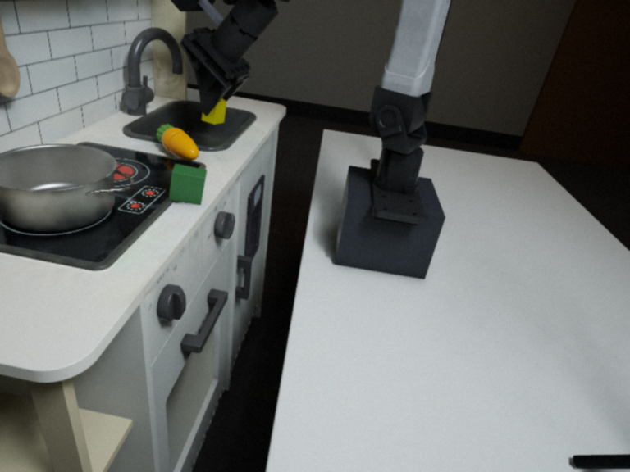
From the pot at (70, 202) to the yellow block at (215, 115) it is 15.0 in.
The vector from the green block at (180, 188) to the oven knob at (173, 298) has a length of 5.4 in.
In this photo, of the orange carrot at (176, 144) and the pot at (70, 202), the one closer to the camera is the pot.
